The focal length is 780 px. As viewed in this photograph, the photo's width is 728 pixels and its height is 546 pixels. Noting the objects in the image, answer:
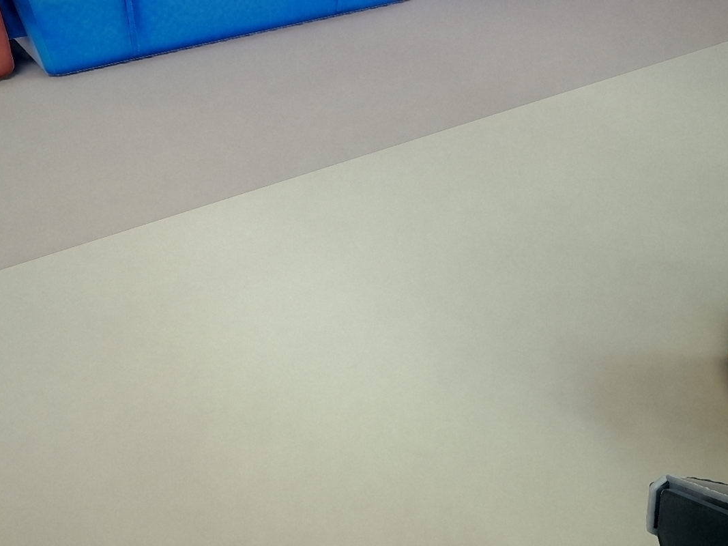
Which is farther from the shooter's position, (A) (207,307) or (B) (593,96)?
(B) (593,96)

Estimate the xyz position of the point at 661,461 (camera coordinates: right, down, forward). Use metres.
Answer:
(0.067, 0.042, 0.174)

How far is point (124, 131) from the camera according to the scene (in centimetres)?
33.4

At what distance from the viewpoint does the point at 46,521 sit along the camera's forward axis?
167mm

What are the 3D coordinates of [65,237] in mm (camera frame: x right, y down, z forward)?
(-101, -12, 265)

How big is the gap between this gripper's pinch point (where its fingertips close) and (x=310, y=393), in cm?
12.7

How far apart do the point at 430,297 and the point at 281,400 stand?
0.190 feet

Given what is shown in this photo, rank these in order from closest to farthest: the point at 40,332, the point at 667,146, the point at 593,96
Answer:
1. the point at 40,332
2. the point at 667,146
3. the point at 593,96

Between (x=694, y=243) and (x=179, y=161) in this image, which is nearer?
(x=694, y=243)

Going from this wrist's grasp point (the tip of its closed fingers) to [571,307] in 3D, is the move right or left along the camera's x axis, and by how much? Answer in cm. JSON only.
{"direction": "right", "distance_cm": 6.4}

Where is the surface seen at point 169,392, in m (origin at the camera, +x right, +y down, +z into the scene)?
(-0.049, 0.030, 0.199)

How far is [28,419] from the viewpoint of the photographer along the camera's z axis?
193mm

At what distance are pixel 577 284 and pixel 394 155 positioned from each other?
0.106 m

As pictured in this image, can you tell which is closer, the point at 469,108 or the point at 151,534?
the point at 151,534

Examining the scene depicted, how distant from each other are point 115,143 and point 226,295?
125 millimetres

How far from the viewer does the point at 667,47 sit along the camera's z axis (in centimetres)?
40.3

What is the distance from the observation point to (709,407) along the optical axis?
0.187m

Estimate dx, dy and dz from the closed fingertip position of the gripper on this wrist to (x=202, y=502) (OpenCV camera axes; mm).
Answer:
(-30, 30, 99)

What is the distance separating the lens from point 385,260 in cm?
24.6

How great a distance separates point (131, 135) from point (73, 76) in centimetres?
9.0

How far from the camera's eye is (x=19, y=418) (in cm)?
19.3

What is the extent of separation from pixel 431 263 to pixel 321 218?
4.7 cm

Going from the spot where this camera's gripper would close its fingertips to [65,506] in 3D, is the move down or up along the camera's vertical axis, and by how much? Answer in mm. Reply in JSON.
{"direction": "down", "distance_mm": 31}

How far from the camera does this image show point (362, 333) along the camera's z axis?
216 mm

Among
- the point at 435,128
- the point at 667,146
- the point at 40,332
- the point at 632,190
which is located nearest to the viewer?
the point at 40,332

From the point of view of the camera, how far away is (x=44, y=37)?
379mm

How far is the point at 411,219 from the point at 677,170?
10.5 cm
